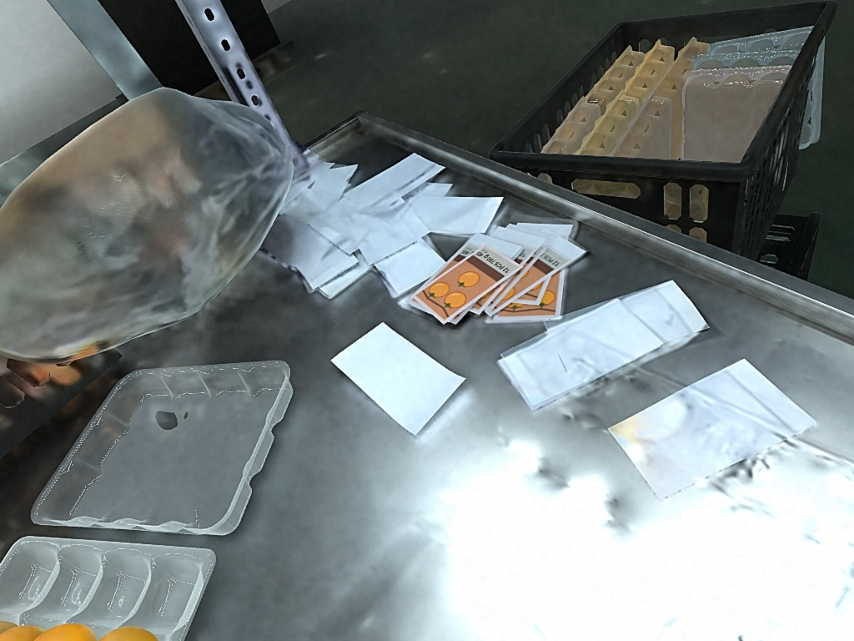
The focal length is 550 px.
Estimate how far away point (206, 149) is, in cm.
53.1
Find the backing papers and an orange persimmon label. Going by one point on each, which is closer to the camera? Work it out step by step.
Backing papers: pixel (584, 349), depth ≈ 45.6 cm
Orange persimmon label: pixel (460, 287), depth ≈ 54.2 cm
Comparison: 45.6 < 54.2
Closer to the camera: backing papers
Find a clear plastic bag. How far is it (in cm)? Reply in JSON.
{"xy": [108, 234], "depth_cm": 45.6}
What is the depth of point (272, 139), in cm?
59.9
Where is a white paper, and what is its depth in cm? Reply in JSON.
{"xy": [661, 306], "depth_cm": 46.2}
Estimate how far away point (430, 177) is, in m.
0.70
